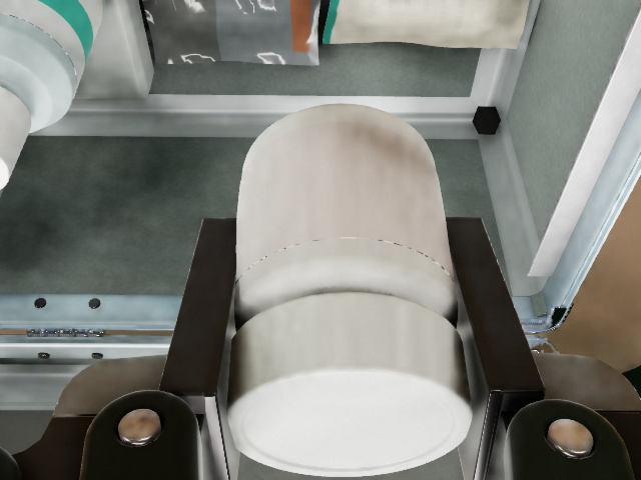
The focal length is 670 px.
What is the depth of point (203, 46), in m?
0.293
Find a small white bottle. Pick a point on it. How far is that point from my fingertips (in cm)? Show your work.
Where the fingertips would meet: pixel (341, 268), depth: about 11.3 cm
Small white bottle: pixel (333, 355), depth: about 7.7 cm
Forward = object depth - fingertip depth = 7.7 - 11.3 = -3.6 cm
Right of the fingertips: about -0.2 cm
Down from the fingertips: about 0.8 cm
Straight-line distance = sqrt(forward^2 + right^2 + down^2) = sqrt((-3.6)^2 + (-0.2)^2 + 0.8^2) = 3.7 cm
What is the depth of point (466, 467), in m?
0.090
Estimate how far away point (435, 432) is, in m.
0.089
